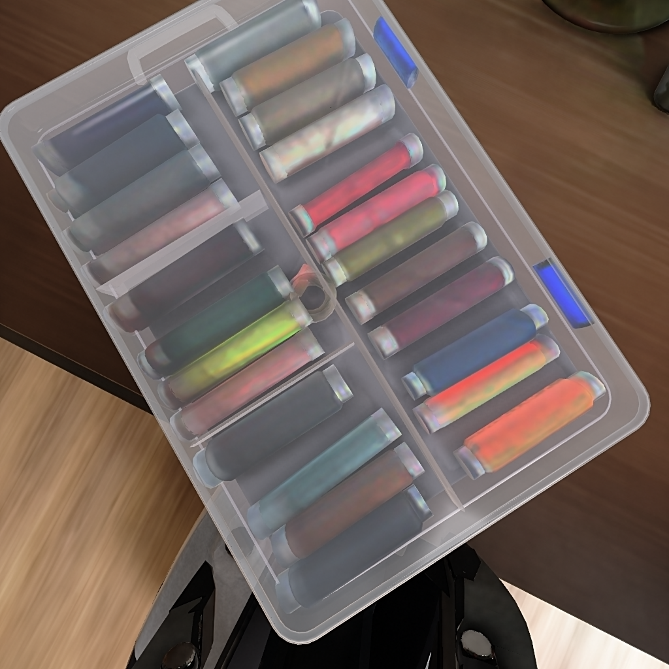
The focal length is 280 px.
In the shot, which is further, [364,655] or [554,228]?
[364,655]

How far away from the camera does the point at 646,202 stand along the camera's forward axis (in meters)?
0.160

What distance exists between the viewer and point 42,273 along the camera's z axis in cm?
15.6

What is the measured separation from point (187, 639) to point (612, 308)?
0.239m

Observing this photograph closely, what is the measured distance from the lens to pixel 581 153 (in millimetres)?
162

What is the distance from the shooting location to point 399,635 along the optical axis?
0.521 meters

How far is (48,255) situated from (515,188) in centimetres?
26.5

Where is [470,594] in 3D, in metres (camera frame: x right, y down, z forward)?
(0.042, 0.081, 0.088)

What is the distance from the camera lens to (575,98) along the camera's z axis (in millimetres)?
164

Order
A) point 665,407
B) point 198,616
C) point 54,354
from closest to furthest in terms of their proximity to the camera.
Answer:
point 198,616, point 665,407, point 54,354

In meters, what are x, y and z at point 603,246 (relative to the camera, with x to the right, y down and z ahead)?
(0.151, -0.049, 0.158)

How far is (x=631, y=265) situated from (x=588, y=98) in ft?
0.331

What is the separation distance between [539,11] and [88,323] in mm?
318

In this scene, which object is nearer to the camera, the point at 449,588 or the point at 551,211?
the point at 449,588

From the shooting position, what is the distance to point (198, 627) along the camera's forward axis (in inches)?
3.70

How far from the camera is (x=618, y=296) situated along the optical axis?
156mm

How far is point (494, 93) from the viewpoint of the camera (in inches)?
6.46

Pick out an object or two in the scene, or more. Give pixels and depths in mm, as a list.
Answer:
- clear thread spool box [351,348]: 103 mm
